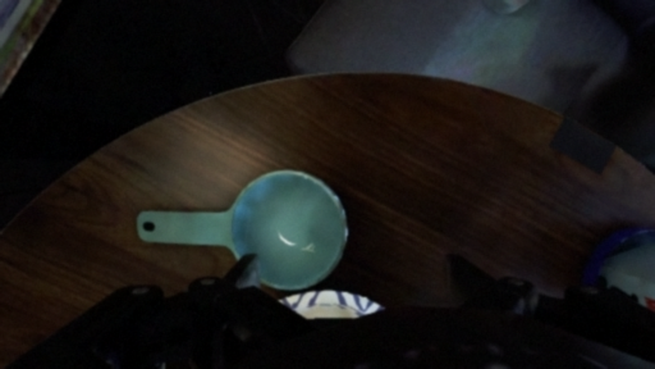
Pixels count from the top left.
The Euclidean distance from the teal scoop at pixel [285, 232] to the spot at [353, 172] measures 0.071 meters.
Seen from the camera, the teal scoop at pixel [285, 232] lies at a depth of 0.260 meters.
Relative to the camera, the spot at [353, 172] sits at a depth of 0.264 meters.
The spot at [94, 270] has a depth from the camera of 0.259 meters.
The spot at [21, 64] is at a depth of 0.496 meters.
